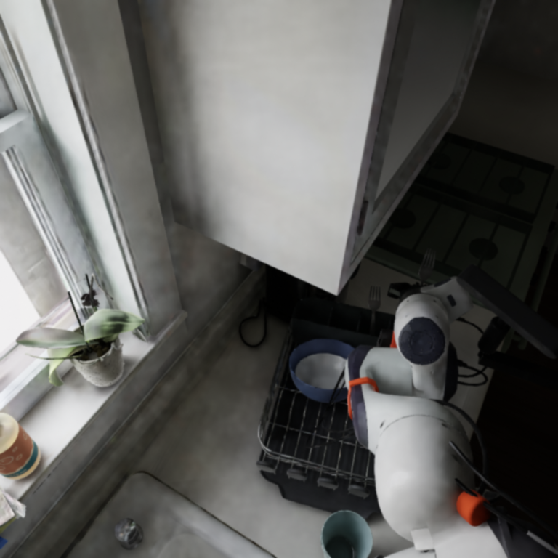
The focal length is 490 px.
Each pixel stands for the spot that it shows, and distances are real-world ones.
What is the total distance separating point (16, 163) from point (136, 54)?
0.698ft

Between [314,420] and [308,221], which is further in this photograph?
[314,420]

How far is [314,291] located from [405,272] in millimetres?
357

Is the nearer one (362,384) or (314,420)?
(362,384)

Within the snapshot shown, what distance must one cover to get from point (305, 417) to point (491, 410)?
1.371m

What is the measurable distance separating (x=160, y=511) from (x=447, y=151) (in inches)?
60.18

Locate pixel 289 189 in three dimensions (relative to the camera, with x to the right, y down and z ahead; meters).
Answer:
(0.014, -0.122, 0.674)

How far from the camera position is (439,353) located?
2.390ft

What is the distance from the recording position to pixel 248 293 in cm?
129.8

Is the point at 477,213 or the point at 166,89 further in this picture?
the point at 477,213

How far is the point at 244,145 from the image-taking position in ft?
2.176

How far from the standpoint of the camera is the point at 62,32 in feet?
1.698

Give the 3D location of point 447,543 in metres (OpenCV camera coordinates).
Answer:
(0.158, 0.249, 0.461)

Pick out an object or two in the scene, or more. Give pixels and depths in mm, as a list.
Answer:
- chrome air gap cap [130,535]: 913 mm
- teal cup [357,535]: 906 mm
- blue bowl [321,393]: 1023 mm
- potted orchid [97,341]: 823 mm

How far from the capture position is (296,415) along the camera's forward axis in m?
1.116

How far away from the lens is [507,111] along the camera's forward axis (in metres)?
2.032

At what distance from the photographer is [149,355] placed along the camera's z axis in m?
0.942

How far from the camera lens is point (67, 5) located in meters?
0.509
